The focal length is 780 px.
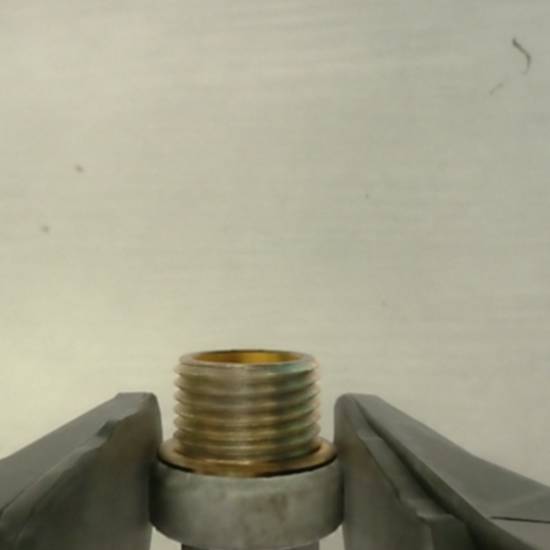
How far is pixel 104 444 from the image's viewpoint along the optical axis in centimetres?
7.7

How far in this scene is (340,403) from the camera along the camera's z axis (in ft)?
0.353

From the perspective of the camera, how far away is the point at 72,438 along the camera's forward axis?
79mm

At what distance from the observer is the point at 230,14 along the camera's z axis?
233 millimetres

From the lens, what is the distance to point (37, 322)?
0.233m

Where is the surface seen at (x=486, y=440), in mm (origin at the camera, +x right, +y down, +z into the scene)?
(63, 50, 235)

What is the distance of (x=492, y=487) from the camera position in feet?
0.205

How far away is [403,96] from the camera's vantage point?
0.234m

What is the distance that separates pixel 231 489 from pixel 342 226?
0.147 metres

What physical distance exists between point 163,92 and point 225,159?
0.091ft

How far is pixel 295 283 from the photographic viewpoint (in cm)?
23.4

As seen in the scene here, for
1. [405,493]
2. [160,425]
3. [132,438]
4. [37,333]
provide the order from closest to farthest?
[405,493] → [132,438] → [160,425] → [37,333]

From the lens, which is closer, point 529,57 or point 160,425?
point 160,425

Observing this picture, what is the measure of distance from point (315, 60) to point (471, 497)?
0.192 m

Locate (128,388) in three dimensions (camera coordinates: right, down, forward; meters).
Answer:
(-0.044, 0.034, 0.233)

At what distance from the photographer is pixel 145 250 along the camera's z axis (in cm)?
23.3

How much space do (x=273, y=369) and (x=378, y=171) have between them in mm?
145

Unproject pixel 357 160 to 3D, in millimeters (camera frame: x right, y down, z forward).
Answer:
(25, -35, 234)

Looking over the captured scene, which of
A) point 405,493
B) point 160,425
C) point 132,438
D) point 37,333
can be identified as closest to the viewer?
point 405,493

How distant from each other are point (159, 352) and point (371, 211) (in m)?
0.077

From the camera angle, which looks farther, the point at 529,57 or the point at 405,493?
the point at 529,57

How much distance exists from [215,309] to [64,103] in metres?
0.077

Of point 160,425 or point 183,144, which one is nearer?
point 160,425
